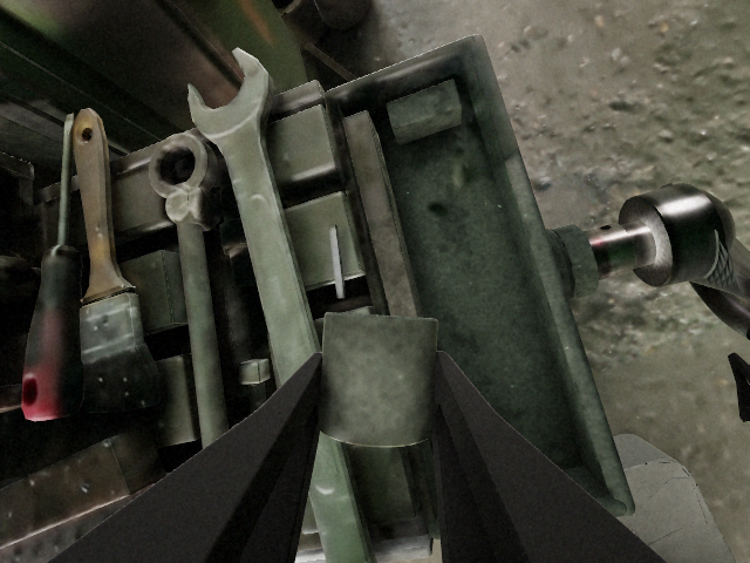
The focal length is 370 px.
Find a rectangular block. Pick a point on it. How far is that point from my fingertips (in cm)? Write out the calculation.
Where the fingertips would meet: at (378, 367), depth ≈ 11.1 cm
Rectangular block: at (433, 112), depth ≈ 20.8 cm
Ahead = object depth − fingertip depth = 20.8 − 11.1 = 9.7 cm
Right of the fingertips ≈ 3.2 cm
Down from the fingertips ≈ -12.2 cm
Total distance = √(ahead² + right² + down²) = √(9.7² + 3.2² + (-12.2)²) = 15.9 cm
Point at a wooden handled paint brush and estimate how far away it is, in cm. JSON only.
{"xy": [113, 355], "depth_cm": 19.8}
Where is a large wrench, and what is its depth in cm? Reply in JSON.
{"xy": [272, 246], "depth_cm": 18.4}
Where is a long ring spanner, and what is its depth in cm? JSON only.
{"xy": [193, 205], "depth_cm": 20.2}
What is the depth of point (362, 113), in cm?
20.6
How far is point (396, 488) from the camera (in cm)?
16.7
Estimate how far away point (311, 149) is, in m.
0.20
